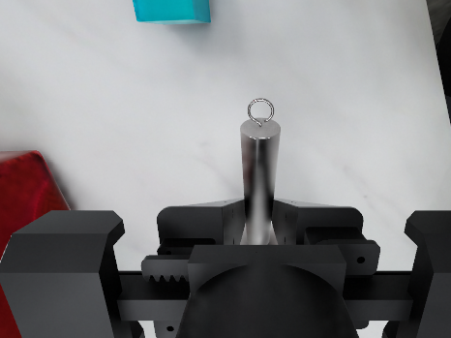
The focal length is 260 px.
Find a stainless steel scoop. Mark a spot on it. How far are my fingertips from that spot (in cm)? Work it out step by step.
Where the fingertips would meet: at (260, 203), depth ≈ 18.7 cm
Stainless steel scoop: at (258, 181), depth ≈ 14.2 cm
Ahead = object depth - fingertip depth = 14.2 - 18.7 = -4.5 cm
Right of the fingertips ≈ -0.2 cm
Down from the fingertips ≈ -1.5 cm
Distance = √(ahead² + right² + down²) = √((-4.5)² + (-0.2)² + (-1.5)²) = 4.7 cm
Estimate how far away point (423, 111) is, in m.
0.224
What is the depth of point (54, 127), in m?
0.264
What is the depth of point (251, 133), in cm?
12.6
